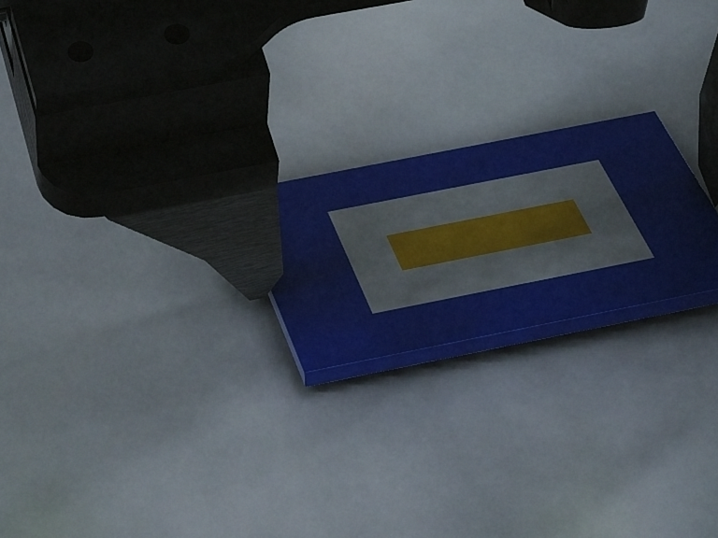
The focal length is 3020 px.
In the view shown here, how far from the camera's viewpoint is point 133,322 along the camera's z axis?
0.456 meters

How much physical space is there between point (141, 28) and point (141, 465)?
0.279ft

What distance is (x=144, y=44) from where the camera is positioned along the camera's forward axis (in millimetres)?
367

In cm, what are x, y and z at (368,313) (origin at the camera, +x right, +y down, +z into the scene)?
(0.1, 0.7, 44.7)

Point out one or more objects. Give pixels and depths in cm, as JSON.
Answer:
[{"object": "booklet", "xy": [598, 241], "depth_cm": 45.8}]

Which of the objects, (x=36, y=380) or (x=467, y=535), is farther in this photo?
(x=36, y=380)

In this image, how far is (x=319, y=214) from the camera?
46.6 cm

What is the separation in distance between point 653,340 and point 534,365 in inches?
0.74

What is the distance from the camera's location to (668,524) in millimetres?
420

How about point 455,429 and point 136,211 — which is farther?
point 455,429

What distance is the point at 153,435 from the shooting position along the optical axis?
17.17 inches

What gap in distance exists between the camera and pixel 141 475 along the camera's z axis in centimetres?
42.9

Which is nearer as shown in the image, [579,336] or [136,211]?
[136,211]

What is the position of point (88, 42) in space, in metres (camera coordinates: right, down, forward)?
(-0.033, -0.028, 0.367)

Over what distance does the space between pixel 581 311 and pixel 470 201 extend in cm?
3.2

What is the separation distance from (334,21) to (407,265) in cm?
7.6

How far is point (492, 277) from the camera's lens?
1.484 ft

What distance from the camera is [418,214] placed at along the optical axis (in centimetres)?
46.5
